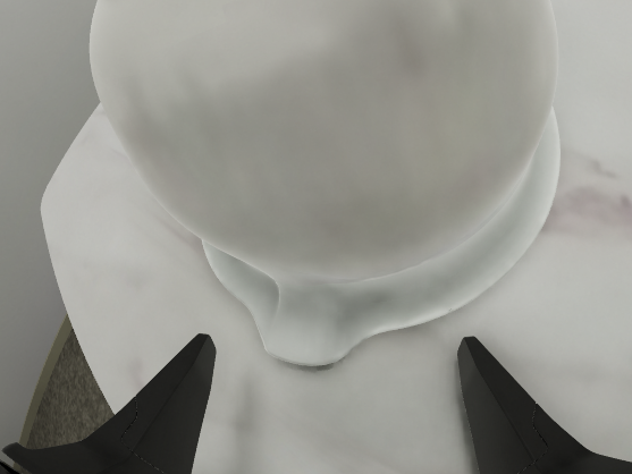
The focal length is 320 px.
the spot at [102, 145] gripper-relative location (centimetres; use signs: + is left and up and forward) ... [23.1, 2.3, 17.6]
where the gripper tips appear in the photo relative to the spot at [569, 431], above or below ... above
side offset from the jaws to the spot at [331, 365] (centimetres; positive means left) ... 0.2
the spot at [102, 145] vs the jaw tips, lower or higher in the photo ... higher
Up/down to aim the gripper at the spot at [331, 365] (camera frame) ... down
